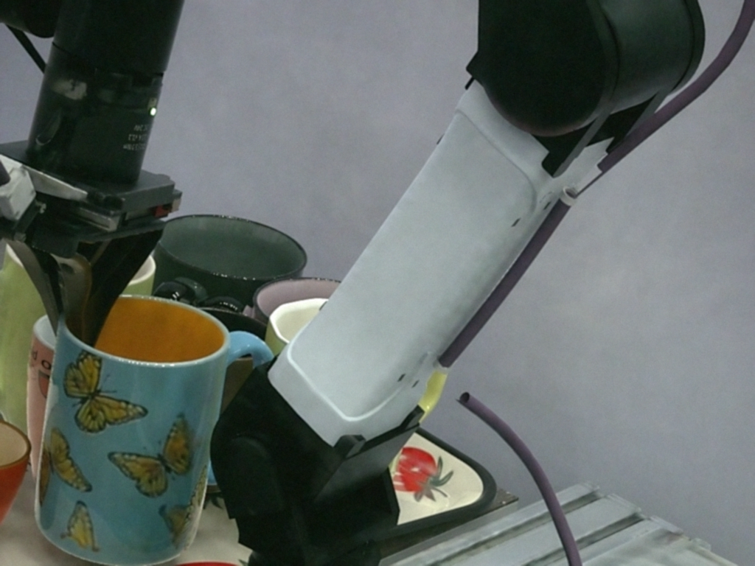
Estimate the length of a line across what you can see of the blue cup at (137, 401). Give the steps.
Real span ≈ 14.0 cm
Endpoints: (70, 554), (181, 303)
Span in pixels = √((181 - 70)² + (554 - 303)²) = 274 px
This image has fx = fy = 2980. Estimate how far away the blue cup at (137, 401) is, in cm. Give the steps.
Distance from the camera = focal length · real span / span in pixels = 2980 · 14.0 / 274 = 152.3 cm
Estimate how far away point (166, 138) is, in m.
1.883
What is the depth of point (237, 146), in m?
1.848
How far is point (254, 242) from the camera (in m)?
1.759
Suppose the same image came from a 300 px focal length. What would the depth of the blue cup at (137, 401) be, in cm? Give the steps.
Distance from the camera = focal length · real span / span in pixels = 300 · 14.0 / 274 = 15.3 cm
